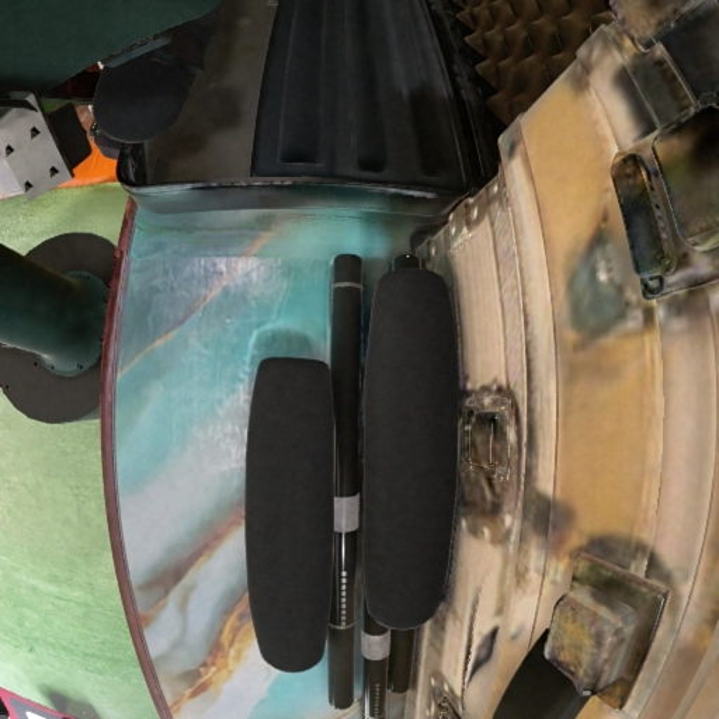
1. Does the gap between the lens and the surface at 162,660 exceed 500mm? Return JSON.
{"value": false}
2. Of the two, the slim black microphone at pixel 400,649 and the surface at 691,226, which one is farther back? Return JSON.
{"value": "slim black microphone at pixel 400,649"}
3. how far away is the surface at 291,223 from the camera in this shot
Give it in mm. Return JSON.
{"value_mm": 256}
